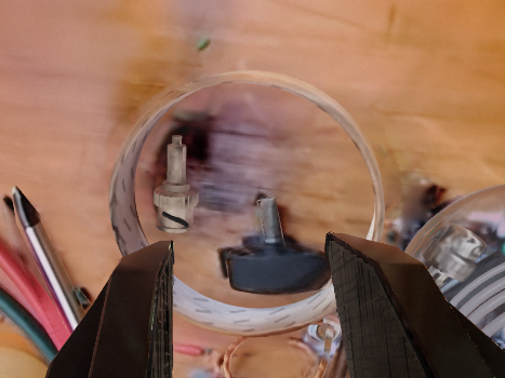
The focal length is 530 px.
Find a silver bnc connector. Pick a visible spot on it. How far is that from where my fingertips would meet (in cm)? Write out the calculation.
Where the fingertips would meet: pixel (257, 228), depth ≈ 10.9 cm
Silver bnc connector: pixel (177, 219), depth ≈ 16.9 cm
Ahead = object depth - fingertip depth = 16.9 - 10.9 = 6.0 cm
Right of the fingertips ≈ -1.8 cm
Down from the fingertips ≈ -0.3 cm
Distance = √(ahead² + right² + down²) = √(6.0² + (-1.8)² + (-0.3)²) = 6.3 cm
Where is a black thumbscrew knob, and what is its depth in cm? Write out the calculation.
Pixel: (275, 259)
Edges: (265, 198), (283, 295)
Apparent span = √((283 - 265)² + (295 - 198)²) = 99 px
True span ≈ 3.2 cm
Distance from the camera = focal length · true span / apparent span = 530 · 3.2 / 99 = 17.1 cm
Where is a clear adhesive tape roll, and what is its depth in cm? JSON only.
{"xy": [123, 217], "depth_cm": 17.4}
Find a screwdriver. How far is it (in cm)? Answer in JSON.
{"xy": [67, 305], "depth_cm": 19.1}
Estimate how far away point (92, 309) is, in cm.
8.3
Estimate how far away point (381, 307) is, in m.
0.076
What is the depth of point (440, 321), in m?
0.068
